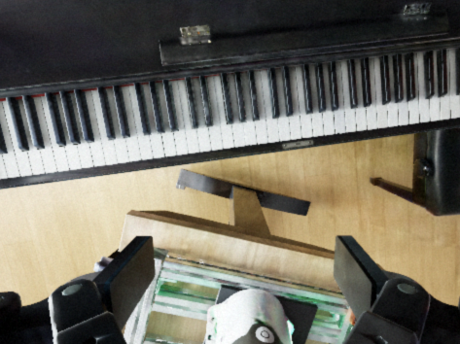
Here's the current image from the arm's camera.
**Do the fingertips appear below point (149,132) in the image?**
yes

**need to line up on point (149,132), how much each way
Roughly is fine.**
left 20 centimetres / up 3 centimetres

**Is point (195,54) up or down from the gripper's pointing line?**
up

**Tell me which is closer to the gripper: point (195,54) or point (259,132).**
point (195,54)

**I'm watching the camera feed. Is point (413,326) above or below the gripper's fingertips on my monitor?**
below

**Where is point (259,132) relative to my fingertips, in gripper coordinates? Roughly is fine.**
right 2 centimetres / up 3 centimetres / forward 41 centimetres

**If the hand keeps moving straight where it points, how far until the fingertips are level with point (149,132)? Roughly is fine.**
40 centimetres

